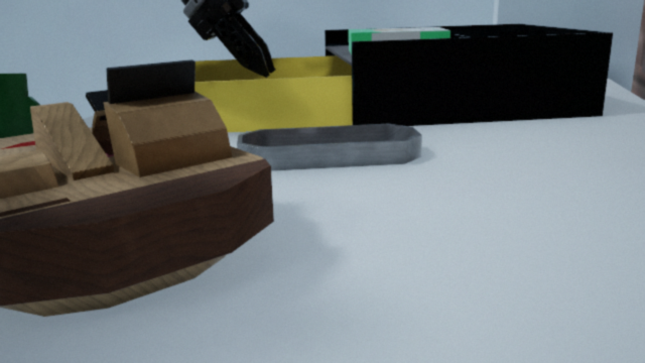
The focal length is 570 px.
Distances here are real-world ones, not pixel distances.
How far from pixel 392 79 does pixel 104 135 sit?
0.966 feet

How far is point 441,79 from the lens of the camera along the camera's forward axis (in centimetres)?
54.5

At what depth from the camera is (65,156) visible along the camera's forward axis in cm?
28.3

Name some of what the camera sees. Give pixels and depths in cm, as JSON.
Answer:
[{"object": "wooden toy", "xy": [66, 229], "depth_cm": 20.0}, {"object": "dish", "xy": [344, 141], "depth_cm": 48.0}]

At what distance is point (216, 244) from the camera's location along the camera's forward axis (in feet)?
0.77

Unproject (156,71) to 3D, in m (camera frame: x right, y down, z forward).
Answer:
(-0.088, -0.058, 0.303)

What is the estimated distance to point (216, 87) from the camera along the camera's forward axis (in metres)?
0.53

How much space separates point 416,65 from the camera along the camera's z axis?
538 mm

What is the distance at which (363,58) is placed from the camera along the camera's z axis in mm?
531

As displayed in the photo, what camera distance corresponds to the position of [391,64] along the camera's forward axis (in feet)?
1.76

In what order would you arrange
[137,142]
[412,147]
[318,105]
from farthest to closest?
[318,105]
[412,147]
[137,142]

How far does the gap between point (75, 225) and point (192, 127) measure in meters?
0.11

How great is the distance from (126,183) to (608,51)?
0.48 metres

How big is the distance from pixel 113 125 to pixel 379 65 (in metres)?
0.30

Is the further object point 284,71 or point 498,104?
point 284,71

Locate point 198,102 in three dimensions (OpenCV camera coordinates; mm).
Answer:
(-67, -43, 310)

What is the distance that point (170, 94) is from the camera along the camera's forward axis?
315mm
